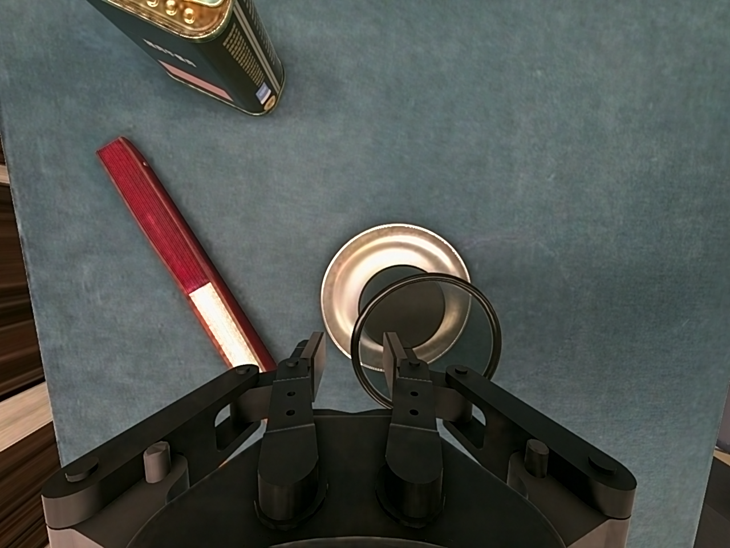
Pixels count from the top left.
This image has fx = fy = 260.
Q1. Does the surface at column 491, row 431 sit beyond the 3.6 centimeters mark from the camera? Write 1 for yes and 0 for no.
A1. 1

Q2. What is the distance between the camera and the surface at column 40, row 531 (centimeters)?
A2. About 50.8 centimeters from the camera.

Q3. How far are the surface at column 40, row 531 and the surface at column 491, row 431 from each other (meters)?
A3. Roughly 0.926 meters in a straight line.

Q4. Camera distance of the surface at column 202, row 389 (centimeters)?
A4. About 9.0 centimeters from the camera.

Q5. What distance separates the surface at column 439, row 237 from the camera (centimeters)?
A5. 22.9 centimeters from the camera.

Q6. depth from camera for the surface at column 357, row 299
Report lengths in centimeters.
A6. Depth: 24.7 centimeters.

